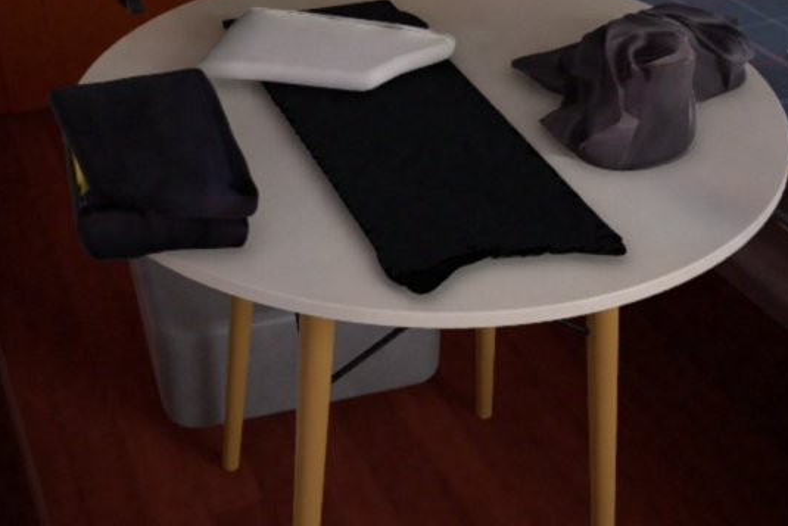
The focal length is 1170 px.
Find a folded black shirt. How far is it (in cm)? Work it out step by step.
Pixel: (124, 123)
Opposite edges: (76, 162), (235, 139)
Size in pixels = sqrt((235 - 76)**2 + (162 - 139)**2) = 161 px
Physical size ~ 15.3 cm
Depth = focal length * physical size / size in pixels = 1170 * 15.3 / 161 = 111.2 cm
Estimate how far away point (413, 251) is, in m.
1.07
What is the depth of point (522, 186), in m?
1.16
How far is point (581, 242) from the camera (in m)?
1.08
